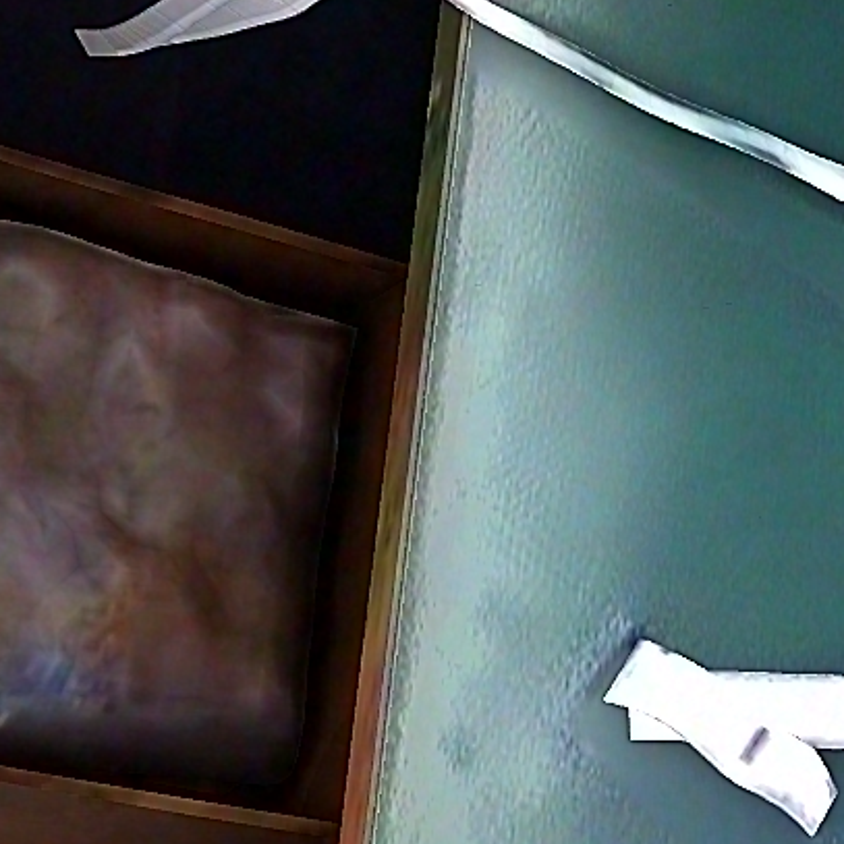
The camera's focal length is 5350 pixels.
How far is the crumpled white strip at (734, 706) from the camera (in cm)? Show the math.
Real size: about 7.6 cm
Edges: (630, 651), (814, 749)
Size in pixels = sqrt((814 - 630)^2 + (749 - 651)^2) = 208 px
Depth = focal length * real size / size in pixels = 5350 * 7.6 / 208 = 195.5 cm
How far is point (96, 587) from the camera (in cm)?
234.2
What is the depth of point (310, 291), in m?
2.479
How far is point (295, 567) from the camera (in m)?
2.396
